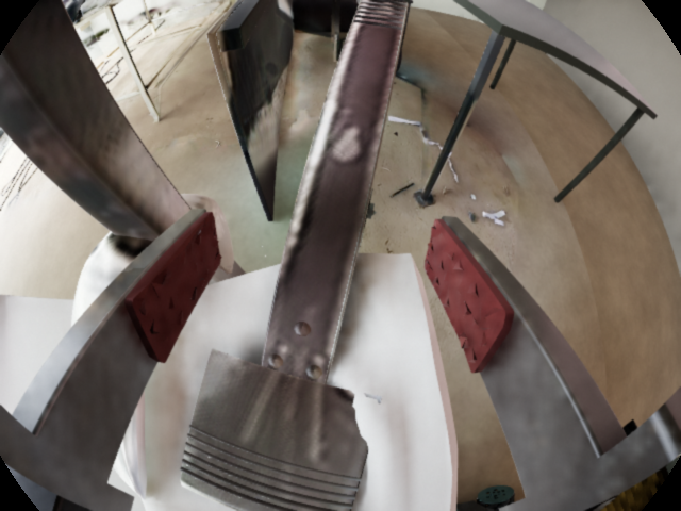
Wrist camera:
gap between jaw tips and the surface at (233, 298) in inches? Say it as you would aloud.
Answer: Two inches.
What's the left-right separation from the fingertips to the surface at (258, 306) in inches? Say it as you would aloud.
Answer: One inch left.
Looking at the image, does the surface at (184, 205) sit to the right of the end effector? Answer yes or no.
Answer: No.
